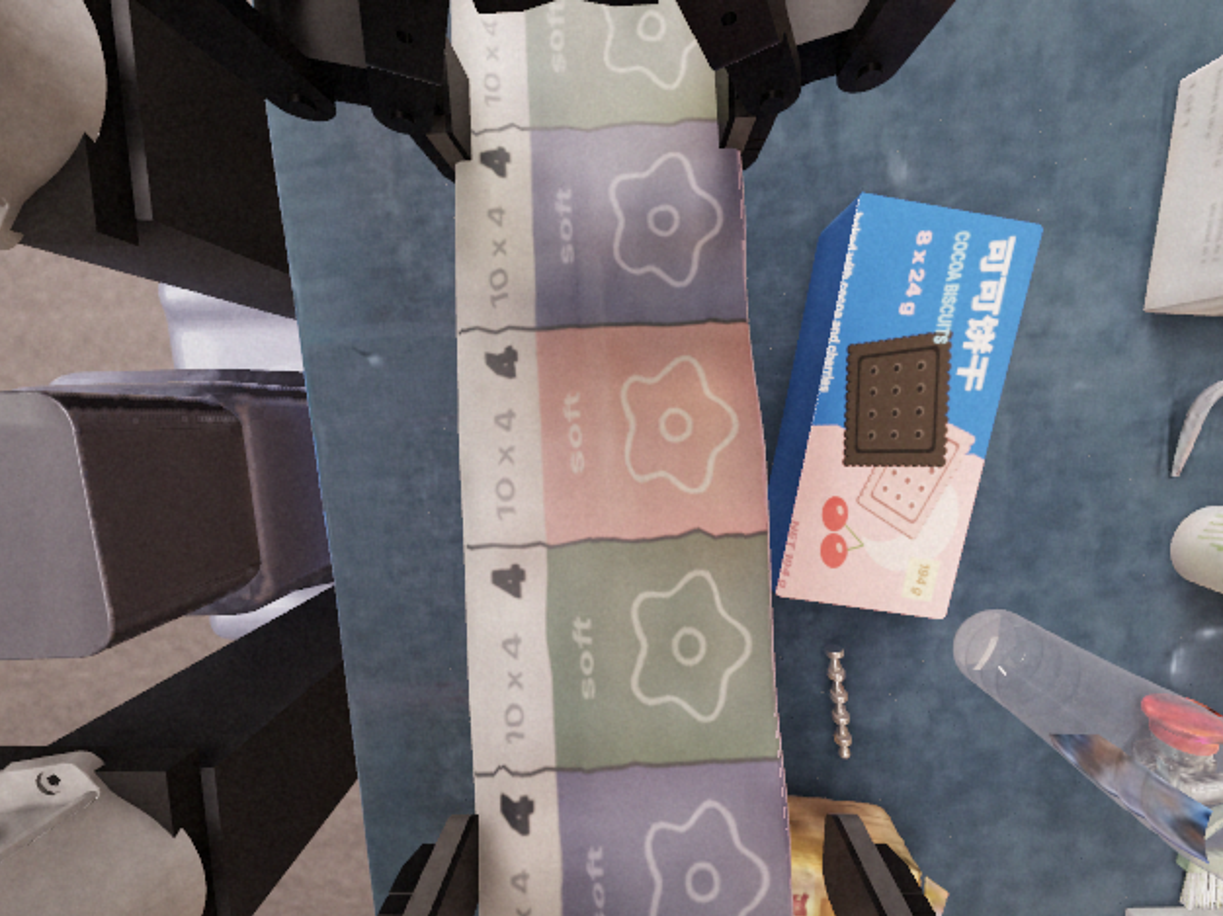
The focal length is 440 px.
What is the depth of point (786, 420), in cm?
26.6
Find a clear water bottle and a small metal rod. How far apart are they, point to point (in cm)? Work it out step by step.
Clear water bottle: pixel (1182, 766), depth ~ 16.9 cm
Small metal rod: pixel (837, 670), depth ~ 28.7 cm
Difference across the image ~ 8.2 cm
Depth difference = 28.7 - 16.9 = 11.8 cm
Distance = sqrt(difference across the image**2 + depth difference**2) = sqrt(8.2**2 + 11.8**2) = 14.4 cm
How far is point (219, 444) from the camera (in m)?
0.352
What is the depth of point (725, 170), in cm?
11.4
